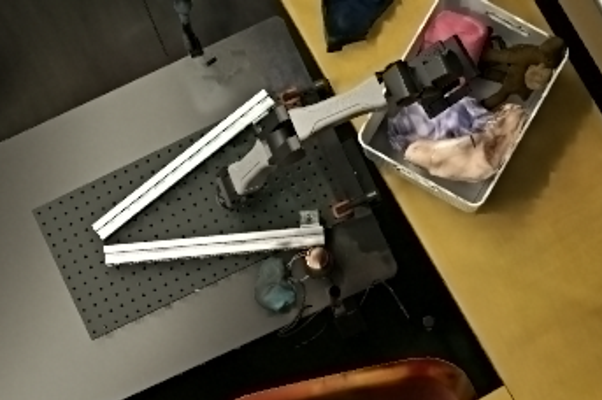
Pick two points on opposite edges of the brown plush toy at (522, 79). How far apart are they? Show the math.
Real size ≈ 12.1 cm
Opposite edges: (518, 44), (525, 101)
Apparent size = sqrt((525 - 518)^2 + (101 - 44)^2) = 57 px
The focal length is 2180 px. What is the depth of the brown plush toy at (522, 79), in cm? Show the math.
Distance = focal length * real size / apparent size = 2180 * 12.1 / 57 = 462.8 cm
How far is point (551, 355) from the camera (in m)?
4.51
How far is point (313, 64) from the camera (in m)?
5.36
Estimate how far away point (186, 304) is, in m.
4.57
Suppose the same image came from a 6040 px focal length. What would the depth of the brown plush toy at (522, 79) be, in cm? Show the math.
Distance = focal length * real size / apparent size = 6040 * 12.1 / 57 = 1282.2 cm
